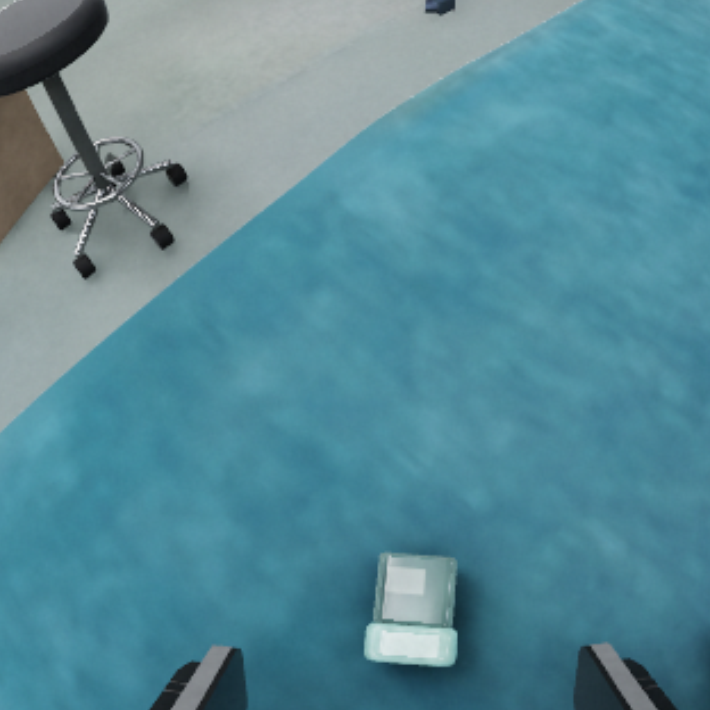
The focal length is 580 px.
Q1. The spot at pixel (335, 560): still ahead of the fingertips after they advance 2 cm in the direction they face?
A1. Yes.

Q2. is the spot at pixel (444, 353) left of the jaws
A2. No.

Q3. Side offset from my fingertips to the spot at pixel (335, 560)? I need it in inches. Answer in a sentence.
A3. Taken left-right from the claw, the spot at pixel (335, 560) is located 1 in to the left.

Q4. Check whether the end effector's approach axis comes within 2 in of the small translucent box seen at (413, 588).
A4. Yes.

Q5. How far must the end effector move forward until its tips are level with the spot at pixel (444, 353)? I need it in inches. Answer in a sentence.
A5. For the fingertips to be even with the spot at pixel (444, 353), the arm must advance 3 in.

